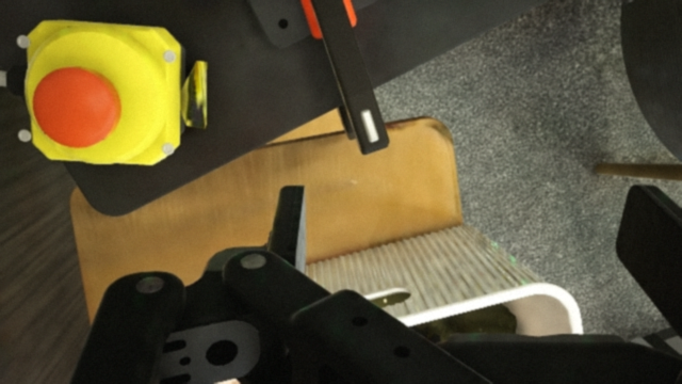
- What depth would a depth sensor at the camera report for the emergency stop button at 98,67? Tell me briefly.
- 10.9 inches or so.
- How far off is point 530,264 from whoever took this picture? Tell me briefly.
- The depth is 49.6 inches.
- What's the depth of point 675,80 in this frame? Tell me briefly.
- 24.2 inches or so.
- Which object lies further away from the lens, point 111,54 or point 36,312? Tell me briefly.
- I think point 36,312.
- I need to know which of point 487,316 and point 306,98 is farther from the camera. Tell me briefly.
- The more distant is point 487,316.
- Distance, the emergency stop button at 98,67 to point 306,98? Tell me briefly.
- About 4.7 inches apart.
